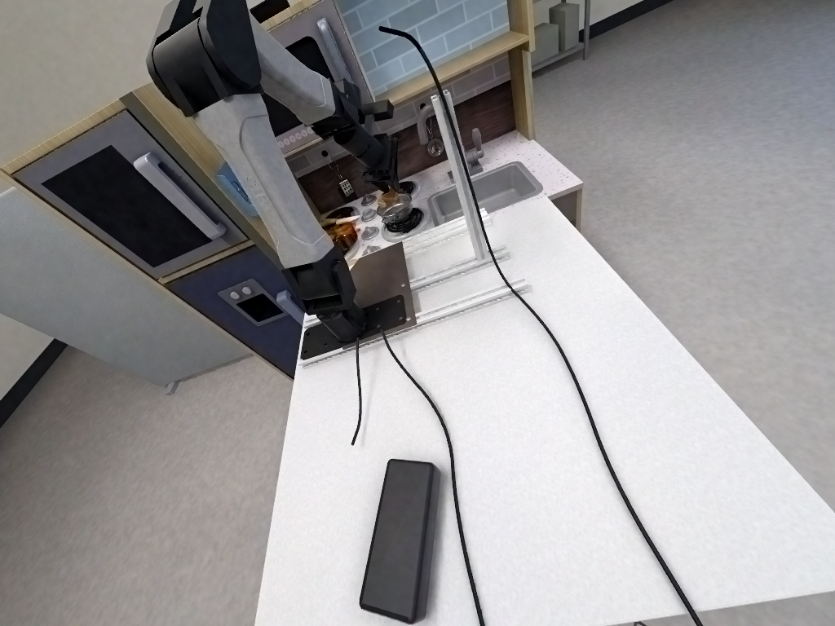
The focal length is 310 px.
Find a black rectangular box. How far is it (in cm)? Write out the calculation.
Position in the image: (389, 560)
Edge pixels: (371, 538), (433, 544)
Size in the image = √((433 − 371)² + (544 − 538)²) = 62 px
Actual size ≈ 6.3 cm
Depth = focal length × actual size ÷ size in the image = 310 × 6.3 ÷ 62 = 31.5 cm
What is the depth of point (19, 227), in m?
1.02
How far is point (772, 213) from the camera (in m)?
1.13
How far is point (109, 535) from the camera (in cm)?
127.4
